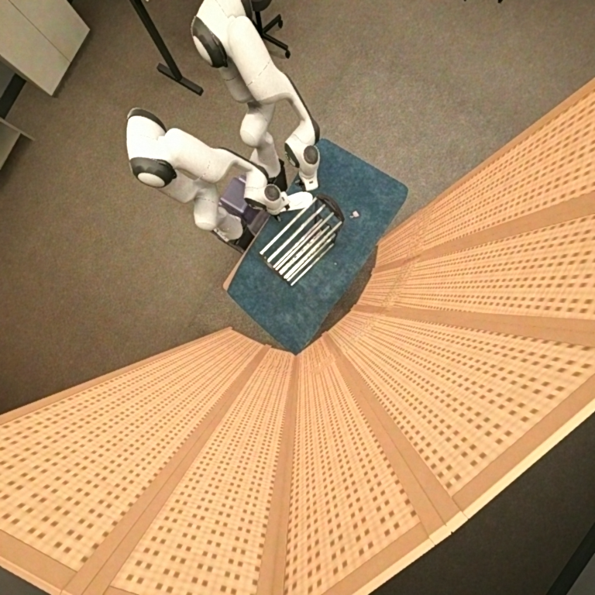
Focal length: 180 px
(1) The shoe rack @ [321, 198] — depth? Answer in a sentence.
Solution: I'd say 84.0 cm.
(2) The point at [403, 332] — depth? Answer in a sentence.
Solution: I'd say 84.7 cm.
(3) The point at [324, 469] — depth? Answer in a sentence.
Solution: I'd say 53.8 cm.
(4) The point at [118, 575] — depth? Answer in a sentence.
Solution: I'd say 35.3 cm.
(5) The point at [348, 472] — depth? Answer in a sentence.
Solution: I'd say 48.1 cm.
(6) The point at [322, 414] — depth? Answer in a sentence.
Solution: I'd say 77.3 cm.
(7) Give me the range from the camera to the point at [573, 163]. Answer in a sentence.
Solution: The depth is 49.7 cm.
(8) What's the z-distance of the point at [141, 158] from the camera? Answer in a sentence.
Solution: I'd say 53.0 cm.
